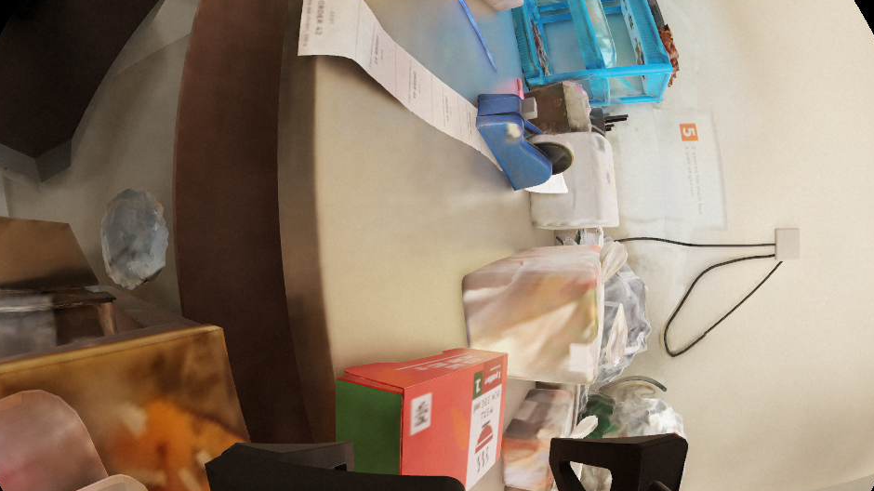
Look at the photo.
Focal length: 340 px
**Question:** How far do I need to slide sideways to line up with the large package at (549, 336)?
(A) 9.6 centimetres right
(B) 9.6 centimetres left
**Answer:** A

**Question:** How far do I need to slide sideways to line up with the spot at pixel (501, 366)?
(A) 4.9 centimetres right
(B) 4.9 centimetres left
**Answer:** A

**Question:** How far do I need to slide sideways to line up with the spot at pixel (364, 292)?
(A) 5.4 centimetres left
(B) 5.4 centimetres right
**Answer:** A

**Question:** How far do I need to slide sideways to line up with the spot at pixel (350, 33)?
(A) 6.3 centimetres right
(B) 6.3 centimetres left
**Answer:** B

**Question:** How far in front of the tool tip does the large package at (549, 336) sit along the gripper's axis, ignoring sideways offset?
(A) 8.3 centimetres
(B) 14.9 centimetres
(C) 26.7 centimetres
(D) 48.0 centimetres
**Answer:** B

